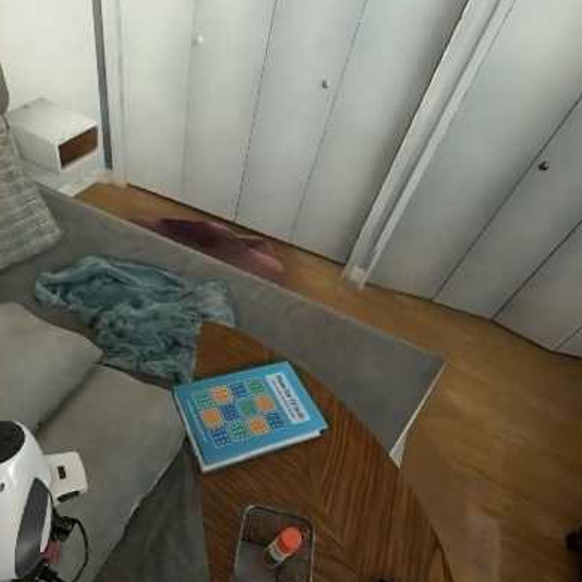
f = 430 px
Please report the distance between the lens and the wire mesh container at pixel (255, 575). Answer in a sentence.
The z-distance from the camera to the wire mesh container at pixel (255, 575) is 55.8 centimetres.

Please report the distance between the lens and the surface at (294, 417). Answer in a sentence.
From the viewpoint of this photo, the surface at (294, 417) is 73.9 centimetres away.

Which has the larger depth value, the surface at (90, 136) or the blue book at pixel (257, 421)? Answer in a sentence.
Of the pair the surface at (90, 136) and the blue book at pixel (257, 421), the one farther out is the surface at (90, 136).

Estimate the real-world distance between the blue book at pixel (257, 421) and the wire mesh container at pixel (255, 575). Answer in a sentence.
Measured point to point, the blue book at pixel (257, 421) and the wire mesh container at pixel (255, 575) are 23.4 centimetres apart.

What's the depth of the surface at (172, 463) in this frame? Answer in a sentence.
From the viewpoint of this photo, the surface at (172, 463) is 111.9 centimetres away.

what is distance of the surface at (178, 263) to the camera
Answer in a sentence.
Along the camera's viewing axis, the surface at (178, 263) is 168.1 centimetres out.

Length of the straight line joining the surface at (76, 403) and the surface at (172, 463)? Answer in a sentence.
The estimated distance from the surface at (172, 463) to the surface at (76, 403) is 31.2 centimetres.

